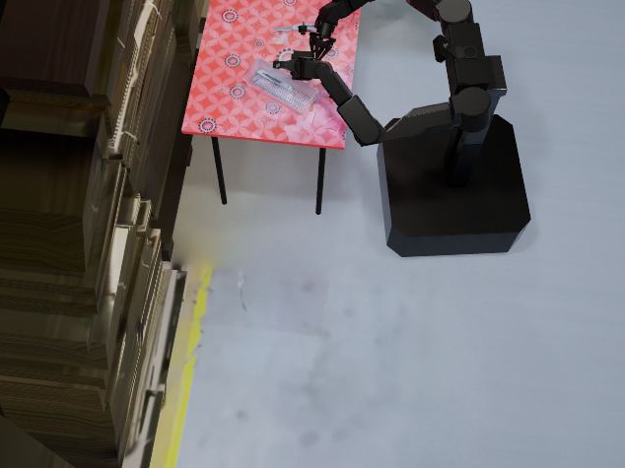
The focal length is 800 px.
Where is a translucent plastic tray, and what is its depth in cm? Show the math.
Location: (300, 97)
Opposite edges: (273, 97), (286, 72)
Size in the image = sqrt((286 - 273)^2 + (97 - 72)^2) = 28 px
Physical size: about 10.6 cm
Depth = focal length * physical size / size in the image = 800 * 10.6 / 28 = 302.9 cm
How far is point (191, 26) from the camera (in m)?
3.478
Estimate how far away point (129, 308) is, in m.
2.882
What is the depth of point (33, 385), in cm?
265.7
